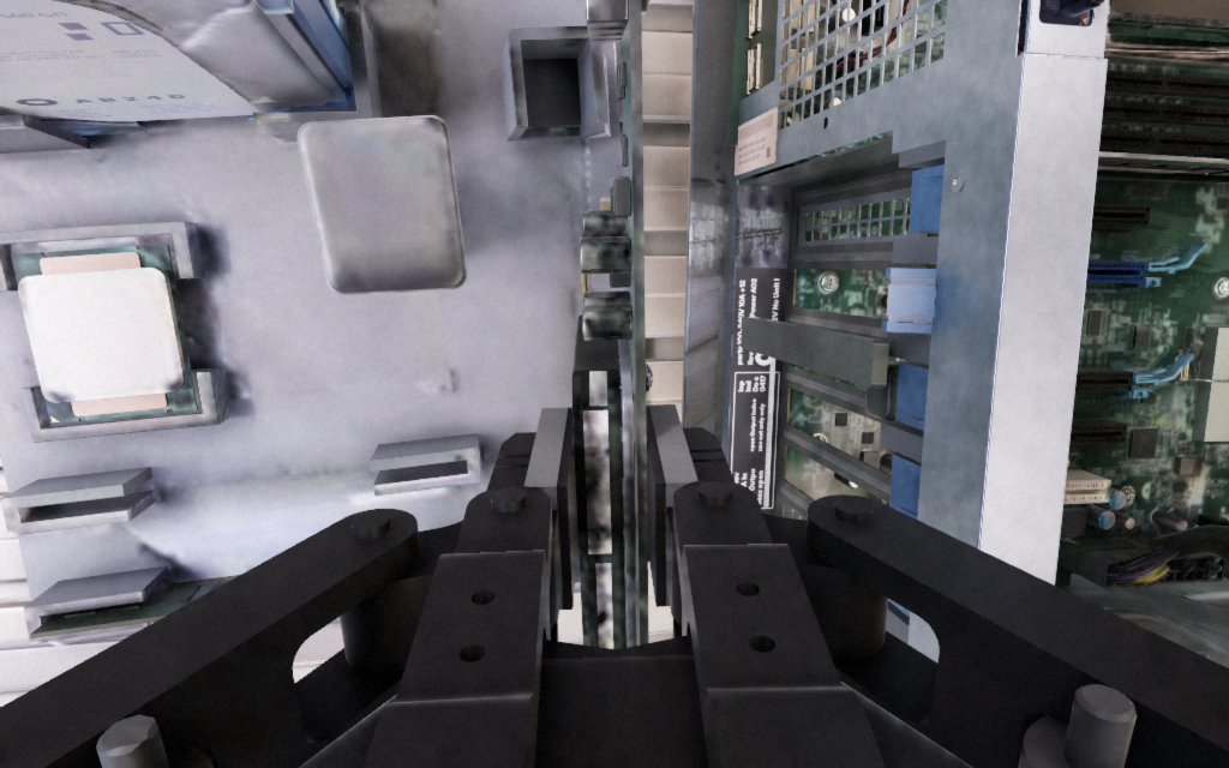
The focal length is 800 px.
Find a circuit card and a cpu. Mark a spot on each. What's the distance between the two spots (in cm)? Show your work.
Circuit card: at (617, 499), depth ≈ 14.0 cm
Cpu: at (94, 316), depth ≈ 25.1 cm
Offset across the image ≈ 17.0 cm
Depth offset = 25.1 - 14.0 = 11.1 cm
Distance = √(offset across the image² + depth offset²) = √(17.0² + 11.1²) = 20.3 cm
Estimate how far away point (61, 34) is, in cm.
15.6
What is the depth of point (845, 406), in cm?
23.9
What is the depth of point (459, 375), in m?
0.286
